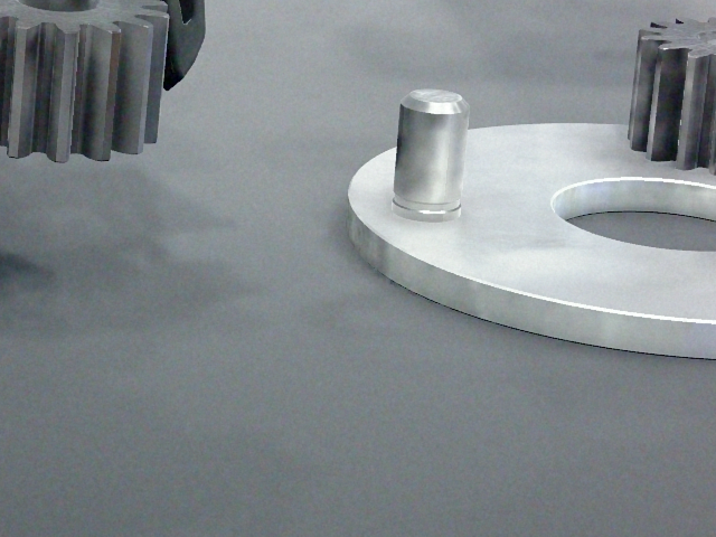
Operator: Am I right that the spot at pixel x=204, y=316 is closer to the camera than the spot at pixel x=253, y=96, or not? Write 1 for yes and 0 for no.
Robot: 1
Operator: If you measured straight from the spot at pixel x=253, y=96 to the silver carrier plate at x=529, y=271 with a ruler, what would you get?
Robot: 15.7cm
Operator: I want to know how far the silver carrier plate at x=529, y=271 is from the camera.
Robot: 58.8cm
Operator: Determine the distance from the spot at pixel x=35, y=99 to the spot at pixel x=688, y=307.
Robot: 13.2cm
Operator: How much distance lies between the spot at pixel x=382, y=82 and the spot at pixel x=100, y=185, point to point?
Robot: 12.1cm
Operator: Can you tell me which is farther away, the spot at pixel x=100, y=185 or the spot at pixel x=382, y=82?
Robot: The spot at pixel x=382, y=82
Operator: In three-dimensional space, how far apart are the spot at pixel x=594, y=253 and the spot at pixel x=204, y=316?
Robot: 8.3cm
